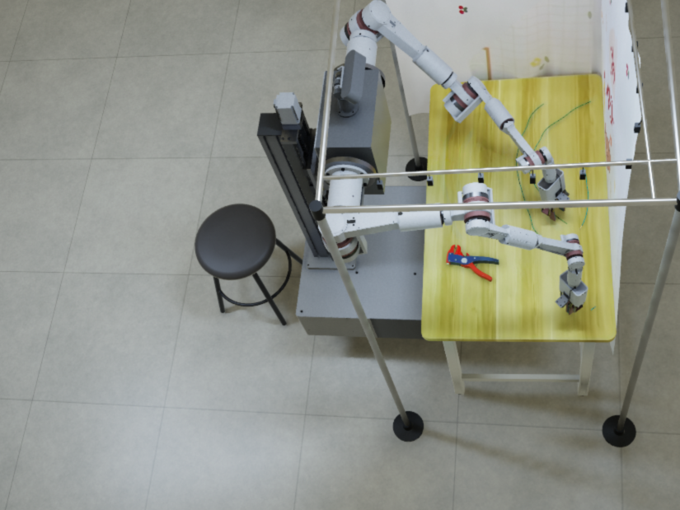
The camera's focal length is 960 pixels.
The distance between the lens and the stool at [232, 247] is 3.66 m.
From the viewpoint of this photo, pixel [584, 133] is 3.28 m away.
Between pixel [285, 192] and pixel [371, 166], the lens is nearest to pixel [371, 166].
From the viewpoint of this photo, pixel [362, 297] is 3.54 m away.
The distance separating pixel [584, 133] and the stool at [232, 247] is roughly 1.36 m.
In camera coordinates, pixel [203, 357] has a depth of 3.99 m.
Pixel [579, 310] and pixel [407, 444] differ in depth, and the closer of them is pixel [579, 310].
